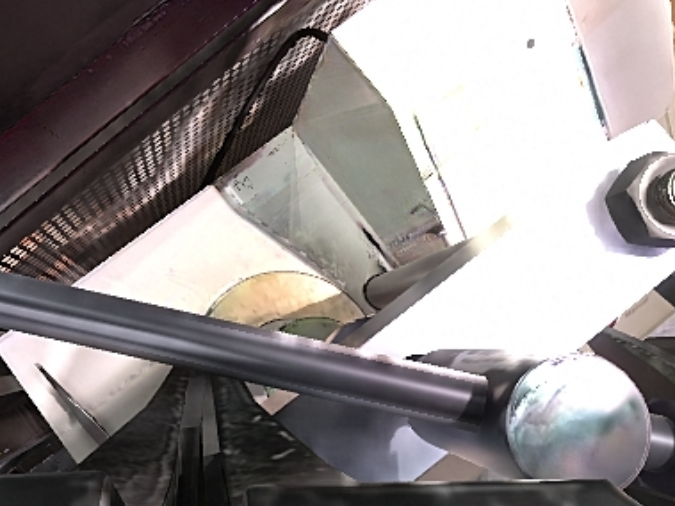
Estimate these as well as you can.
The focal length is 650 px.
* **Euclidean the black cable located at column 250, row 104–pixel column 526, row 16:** 8.2 inches
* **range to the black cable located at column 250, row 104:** 19.9 inches
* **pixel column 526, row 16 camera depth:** 15.1 inches
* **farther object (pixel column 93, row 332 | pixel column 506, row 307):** Pixel column 506, row 307
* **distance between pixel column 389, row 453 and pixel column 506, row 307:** 2.2 inches
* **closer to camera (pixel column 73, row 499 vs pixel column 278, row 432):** Pixel column 73, row 499
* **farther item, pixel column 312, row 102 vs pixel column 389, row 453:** Pixel column 312, row 102
